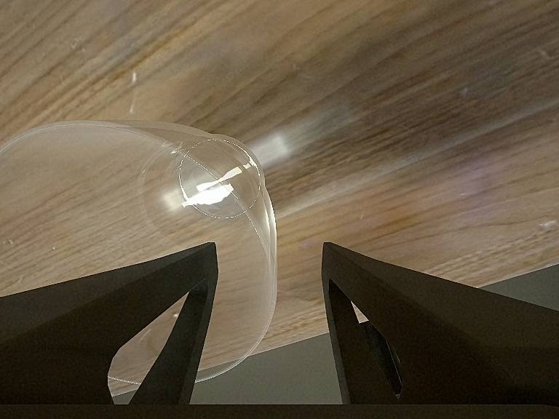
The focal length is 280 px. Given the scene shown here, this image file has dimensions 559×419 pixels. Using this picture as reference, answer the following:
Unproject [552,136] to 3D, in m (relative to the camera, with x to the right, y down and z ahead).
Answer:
(0.155, -0.042, 0.157)

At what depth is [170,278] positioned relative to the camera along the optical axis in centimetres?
6.2

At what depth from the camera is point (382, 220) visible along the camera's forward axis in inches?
7.23

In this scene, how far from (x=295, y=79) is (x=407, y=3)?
0.215 feet

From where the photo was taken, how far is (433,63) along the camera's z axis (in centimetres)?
14.8

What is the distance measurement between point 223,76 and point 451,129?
13.4 cm

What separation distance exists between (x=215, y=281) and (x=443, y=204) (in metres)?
0.15

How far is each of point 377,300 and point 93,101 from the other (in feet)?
0.64

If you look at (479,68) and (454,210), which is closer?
(479,68)

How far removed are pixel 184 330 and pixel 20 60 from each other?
0.19 m

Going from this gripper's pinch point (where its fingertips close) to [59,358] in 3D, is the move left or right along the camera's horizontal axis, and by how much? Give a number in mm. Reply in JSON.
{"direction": "left", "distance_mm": 22}

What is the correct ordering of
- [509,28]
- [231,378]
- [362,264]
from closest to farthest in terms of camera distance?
[362,264]
[509,28]
[231,378]

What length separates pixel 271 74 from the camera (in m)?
0.15

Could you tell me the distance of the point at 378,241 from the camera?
7.48 inches

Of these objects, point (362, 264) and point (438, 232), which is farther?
point (438, 232)

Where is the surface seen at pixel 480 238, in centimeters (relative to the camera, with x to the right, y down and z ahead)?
(13.4, 1.9, 18.4)

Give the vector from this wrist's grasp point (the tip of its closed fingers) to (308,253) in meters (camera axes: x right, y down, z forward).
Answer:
(0.024, 0.014, 0.095)

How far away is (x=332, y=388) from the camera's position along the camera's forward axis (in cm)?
151.3

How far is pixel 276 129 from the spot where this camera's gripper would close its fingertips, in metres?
0.09

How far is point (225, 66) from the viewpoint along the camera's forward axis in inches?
6.12

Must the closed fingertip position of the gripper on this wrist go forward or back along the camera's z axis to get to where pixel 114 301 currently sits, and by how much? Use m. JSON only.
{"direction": "back", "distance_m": 0.060}

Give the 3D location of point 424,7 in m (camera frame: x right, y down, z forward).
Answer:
(0.073, -0.101, 0.139)

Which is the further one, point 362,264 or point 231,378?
point 231,378

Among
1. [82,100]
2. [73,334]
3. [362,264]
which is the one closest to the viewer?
[73,334]

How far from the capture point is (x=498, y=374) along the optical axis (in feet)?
0.08

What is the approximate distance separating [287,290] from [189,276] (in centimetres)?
14.8

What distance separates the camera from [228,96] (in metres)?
0.16
